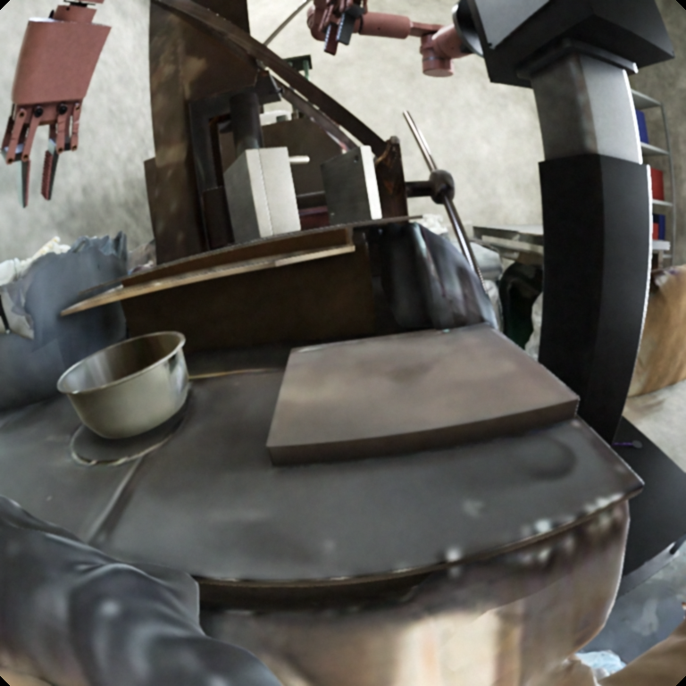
What's the range from the camera to the silver mould block near (263,176)? A rough figure will do. Answer: 29 cm from the camera.
Need depth of the brown flat board near (372,417) from the camera. A rough figure will do. Answer: 15 cm or so.
Which of the spot at pixel (211,215) and the mould plate near (344,187) is at the greater distance from the camera? Answer: The spot at pixel (211,215) is further away.
How far into the scene is the spot at pixel (31,402), counting from the camera? A rough figure will do. Answer: 23 cm.
Tell me how far into the scene the spot at pixel (16,312) sits, measured from the camera. A rough figure will do. Answer: The spot at pixel (16,312) sits about 19 cm away.
What depth does the camera see the spot at pixel (60,121) at? A rough figure will do. Answer: Roughly 18 cm from the viewpoint.
